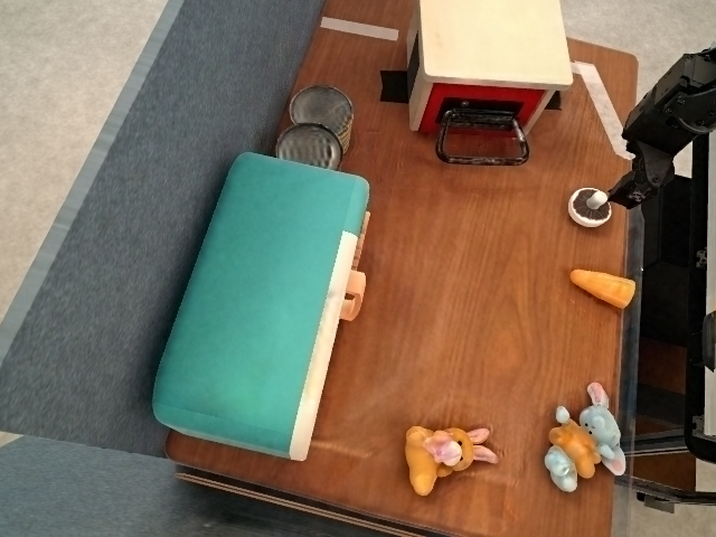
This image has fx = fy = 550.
Depth of the carrot seen at x=604, y=284 from the viewer?
Answer:
About 54.9 cm.
Depth of the light blue plush toy seen at x=600, y=424 from the viewer?
Answer:
About 48.1 cm.
Depth of the toy bunny seen at x=433, y=446 from the viewer?
Answer:
About 46.8 cm.
Depth of the surface at x=467, y=26 from the viewer?
Answer:
About 55.2 cm.
Depth of the light wooden drawer box seen at x=467, y=49 from the viewer?
Answer:
About 54.1 cm.
